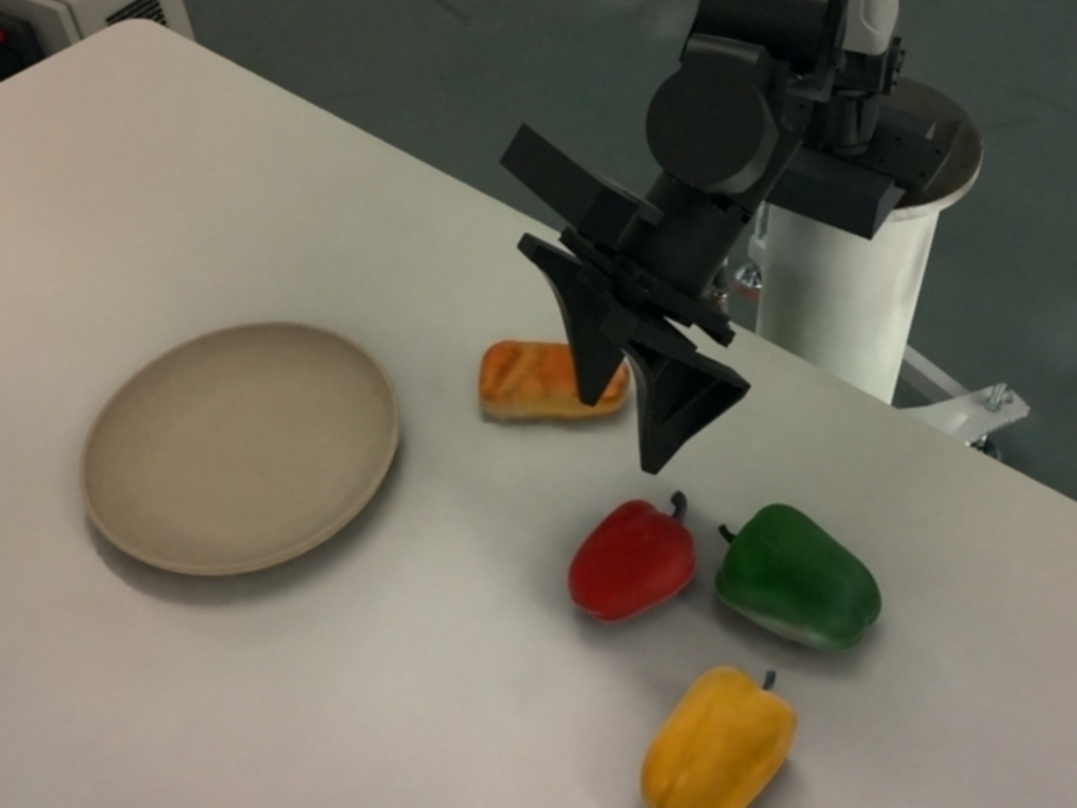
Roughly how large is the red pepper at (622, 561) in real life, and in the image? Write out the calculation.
Real span ≈ 8.4 cm
Opposite edges: (568, 588), (688, 530)
Span in pixels = √((688 − 568)² + (588 − 530)²) = 133 px
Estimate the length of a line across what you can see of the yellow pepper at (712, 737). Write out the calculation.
Real span ≈ 7.6 cm
Opposite edges: (655, 737), (793, 737)
Span in pixels = 793 − 655 = 138 px
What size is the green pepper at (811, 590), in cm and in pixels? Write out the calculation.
Real span ≈ 11.1 cm
Opposite edges: (718, 527), (867, 627)
Span in pixels = √((867 − 718)² + (627 − 527)²) = 179 px
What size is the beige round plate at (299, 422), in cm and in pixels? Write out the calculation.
Real span ≈ 22.2 cm
Opposite edges: (93, 522), (388, 375)
Span in pixels = √((388 − 93)² + (522 − 375)²) = 330 px
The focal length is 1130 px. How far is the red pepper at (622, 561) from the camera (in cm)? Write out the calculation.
Distance = focal length × real span ÷ span in pixels = 1130 × 8.4 ÷ 133 = 71.4 cm
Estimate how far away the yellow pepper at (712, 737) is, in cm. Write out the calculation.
Distance = focal length × real span ÷ span in pixels = 1130 × 7.6 ÷ 138 = 62.2 cm
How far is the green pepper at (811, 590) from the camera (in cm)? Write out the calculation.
Distance = focal length × real span ÷ span in pixels = 1130 × 11.1 ÷ 179 = 70.1 cm
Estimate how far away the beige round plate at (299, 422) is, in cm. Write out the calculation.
Distance = focal length × real span ÷ span in pixels = 1130 × 22.2 ÷ 330 = 76.0 cm
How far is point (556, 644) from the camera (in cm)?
71.7
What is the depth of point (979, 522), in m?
0.772
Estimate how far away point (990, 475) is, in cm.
79.8
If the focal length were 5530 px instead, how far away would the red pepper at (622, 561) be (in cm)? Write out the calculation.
Distance = focal length × real span ÷ span in pixels = 5530 × 8.4 ÷ 133 = 349.3 cm
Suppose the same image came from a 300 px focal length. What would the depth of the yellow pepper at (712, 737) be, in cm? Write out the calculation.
Distance = focal length × real span ÷ span in pixels = 300 × 7.6 ÷ 138 = 16.5 cm
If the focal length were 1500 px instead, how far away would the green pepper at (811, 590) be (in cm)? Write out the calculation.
Distance = focal length × real span ÷ span in pixels = 1500 × 11.1 ÷ 179 = 93.0 cm
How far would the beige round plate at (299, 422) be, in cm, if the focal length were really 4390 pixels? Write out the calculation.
Distance = focal length × real span ÷ span in pixels = 4390 × 22.2 ÷ 330 = 295.3 cm
